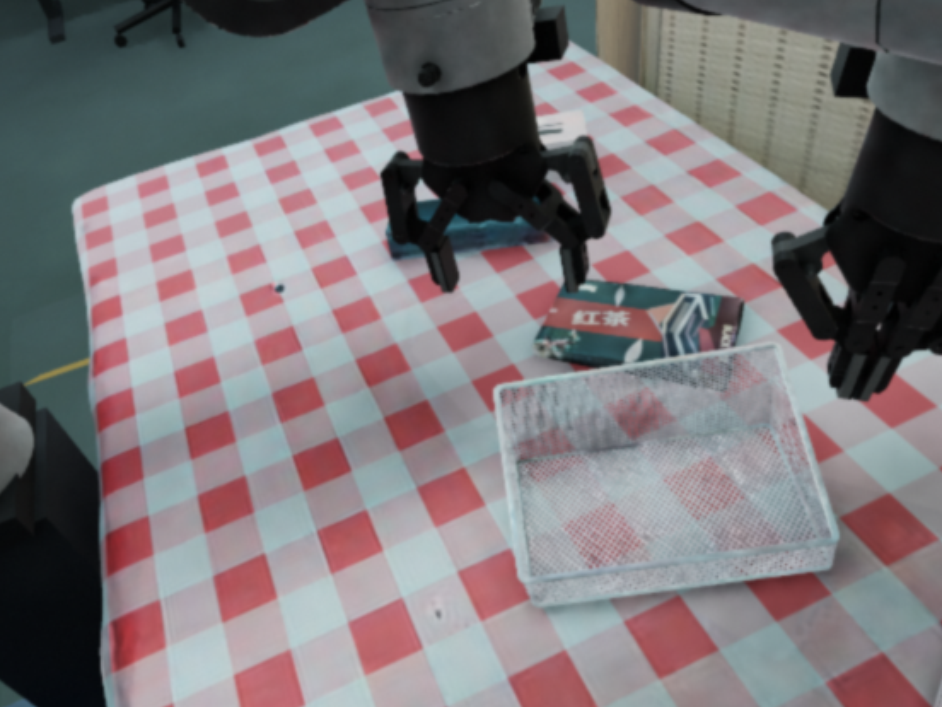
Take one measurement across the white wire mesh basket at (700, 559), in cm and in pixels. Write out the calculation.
True size ≈ 14.9 cm
Edge pixels: (650, 360), (683, 588)
Size in pixels = √((683 - 650)² + (588 - 360)²) = 230 px
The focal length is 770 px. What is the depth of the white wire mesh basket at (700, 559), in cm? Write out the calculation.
Distance = focal length · true size / size in pixels = 770 · 14.9 / 230 = 49.9 cm
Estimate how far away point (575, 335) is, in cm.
65.6
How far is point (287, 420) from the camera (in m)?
0.664
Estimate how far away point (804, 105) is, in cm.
90.5
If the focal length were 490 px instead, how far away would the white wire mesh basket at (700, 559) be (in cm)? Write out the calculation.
Distance = focal length · true size / size in pixels = 490 · 14.9 / 230 = 31.7 cm
